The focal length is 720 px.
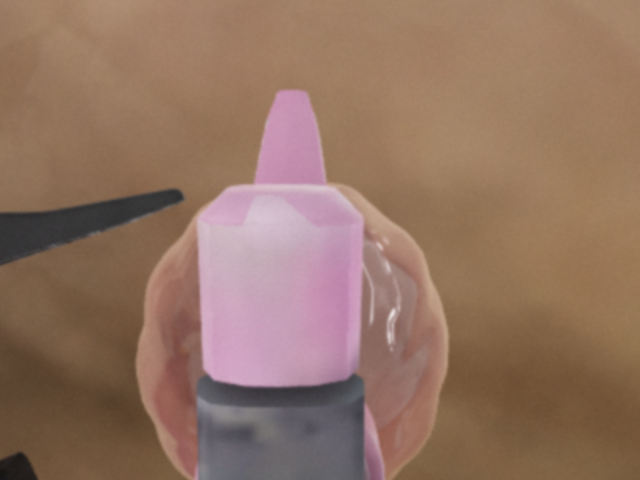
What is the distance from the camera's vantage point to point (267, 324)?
52 millimetres

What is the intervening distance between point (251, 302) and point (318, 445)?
0.014m

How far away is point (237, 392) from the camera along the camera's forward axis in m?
0.056

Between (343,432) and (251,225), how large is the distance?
0.019 meters

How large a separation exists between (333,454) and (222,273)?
18 mm

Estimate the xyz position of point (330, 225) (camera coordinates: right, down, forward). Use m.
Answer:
(0.001, -0.001, 0.051)

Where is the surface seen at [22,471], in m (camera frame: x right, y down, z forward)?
(-0.087, 0.068, 0.211)

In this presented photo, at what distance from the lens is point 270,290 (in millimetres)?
52

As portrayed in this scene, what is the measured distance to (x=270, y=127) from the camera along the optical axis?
0.108 m

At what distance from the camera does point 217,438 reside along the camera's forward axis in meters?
0.057

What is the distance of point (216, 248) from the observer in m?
0.052

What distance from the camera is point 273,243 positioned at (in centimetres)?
5.1

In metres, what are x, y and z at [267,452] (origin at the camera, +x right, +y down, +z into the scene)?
(-0.004, 0.017, 0.057)

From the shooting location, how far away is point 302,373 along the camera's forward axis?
5.4 cm

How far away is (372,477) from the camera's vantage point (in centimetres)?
11.4
